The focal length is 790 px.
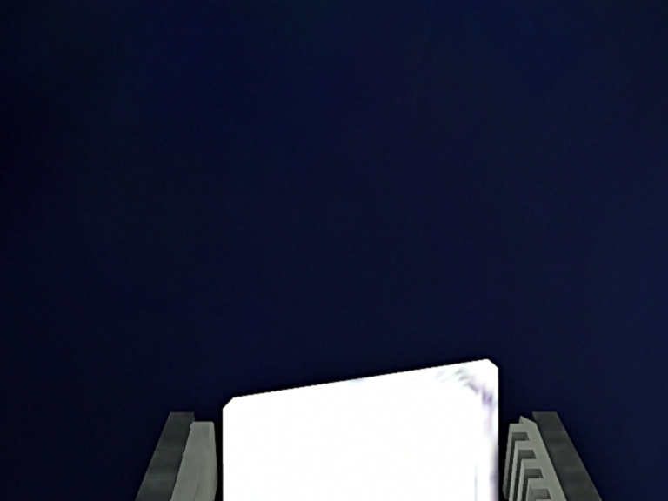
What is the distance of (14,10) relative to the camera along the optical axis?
0.17m

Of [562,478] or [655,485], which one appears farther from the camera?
[655,485]

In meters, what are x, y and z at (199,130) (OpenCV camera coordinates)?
(-0.026, -0.023, 0.154)

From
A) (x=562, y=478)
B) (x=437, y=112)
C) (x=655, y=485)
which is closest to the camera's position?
(x=562, y=478)

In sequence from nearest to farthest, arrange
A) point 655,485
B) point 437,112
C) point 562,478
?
point 562,478 → point 655,485 → point 437,112

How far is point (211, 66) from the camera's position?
15.8 cm

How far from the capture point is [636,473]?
0.13 m

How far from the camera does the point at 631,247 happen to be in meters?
0.14

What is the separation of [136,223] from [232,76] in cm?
3.5

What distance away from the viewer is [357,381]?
0.12m

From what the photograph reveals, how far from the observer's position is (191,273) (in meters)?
0.15

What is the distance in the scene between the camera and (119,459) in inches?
5.42

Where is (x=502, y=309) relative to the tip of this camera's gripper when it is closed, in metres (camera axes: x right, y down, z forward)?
(0.026, -0.019, 0.024)

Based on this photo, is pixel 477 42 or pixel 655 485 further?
pixel 477 42

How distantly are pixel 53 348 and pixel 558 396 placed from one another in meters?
0.09

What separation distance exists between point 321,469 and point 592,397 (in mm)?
51

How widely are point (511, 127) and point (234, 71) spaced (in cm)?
5.6

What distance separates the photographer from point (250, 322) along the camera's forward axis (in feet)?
0.47

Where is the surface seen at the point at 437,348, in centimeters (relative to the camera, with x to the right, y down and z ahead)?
(1.8, 1.7, 14.0)

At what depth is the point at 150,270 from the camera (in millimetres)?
147

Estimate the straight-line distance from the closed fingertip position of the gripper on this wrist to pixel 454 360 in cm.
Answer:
2.9

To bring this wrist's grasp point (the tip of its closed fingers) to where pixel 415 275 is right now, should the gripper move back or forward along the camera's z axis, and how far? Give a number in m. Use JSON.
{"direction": "forward", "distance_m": 0.026}

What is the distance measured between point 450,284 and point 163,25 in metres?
0.08

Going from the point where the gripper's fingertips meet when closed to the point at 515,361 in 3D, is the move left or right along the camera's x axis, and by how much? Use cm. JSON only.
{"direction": "right", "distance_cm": 2.8}

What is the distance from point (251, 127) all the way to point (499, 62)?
5.1cm

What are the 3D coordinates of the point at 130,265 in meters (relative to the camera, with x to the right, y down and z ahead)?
(-0.038, 0.003, 0.148)
